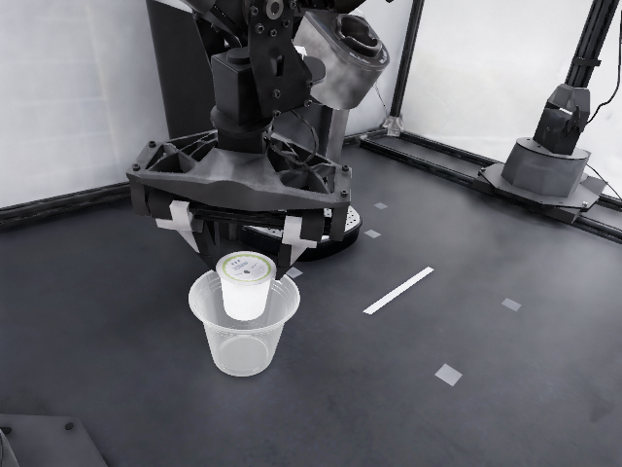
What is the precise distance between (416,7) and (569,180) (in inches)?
21.47

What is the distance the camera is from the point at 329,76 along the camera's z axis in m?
0.448

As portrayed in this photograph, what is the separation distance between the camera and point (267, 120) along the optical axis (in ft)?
0.829

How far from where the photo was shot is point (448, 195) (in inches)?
31.90

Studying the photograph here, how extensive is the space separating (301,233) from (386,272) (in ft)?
0.963

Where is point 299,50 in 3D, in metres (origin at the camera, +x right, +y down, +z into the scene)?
(-0.008, -0.136, 0.308)

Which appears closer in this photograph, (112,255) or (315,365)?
(315,365)

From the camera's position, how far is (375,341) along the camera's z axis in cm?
43.2

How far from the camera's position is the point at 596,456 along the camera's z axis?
0.342 metres

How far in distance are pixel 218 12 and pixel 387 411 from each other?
32.5cm

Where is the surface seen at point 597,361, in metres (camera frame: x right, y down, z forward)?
(0.306, 0.136, 0.442)

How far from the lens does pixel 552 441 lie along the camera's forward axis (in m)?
0.350

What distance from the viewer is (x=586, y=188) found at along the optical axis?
821 millimetres

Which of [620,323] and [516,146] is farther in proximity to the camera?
[516,146]

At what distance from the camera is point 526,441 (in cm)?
34.7

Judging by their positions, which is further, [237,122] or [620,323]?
[620,323]

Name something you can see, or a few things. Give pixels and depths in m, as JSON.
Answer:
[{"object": "white coffee capsule", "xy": [254, 268], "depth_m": 0.354}]

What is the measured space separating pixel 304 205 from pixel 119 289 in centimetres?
29.7
